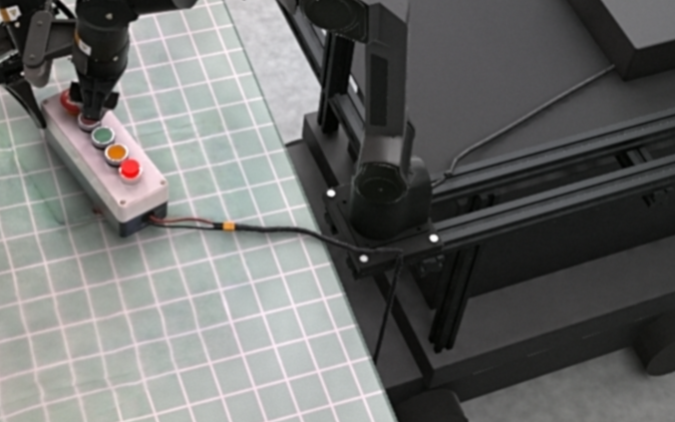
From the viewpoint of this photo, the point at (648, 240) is 2.30 m away.
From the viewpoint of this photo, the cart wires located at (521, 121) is 1.85 m away.
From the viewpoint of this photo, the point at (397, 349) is 2.21 m away.
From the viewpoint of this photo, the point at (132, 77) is 1.76 m away.
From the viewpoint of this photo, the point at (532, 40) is 1.96 m away.
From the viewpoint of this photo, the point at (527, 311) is 2.21 m away.
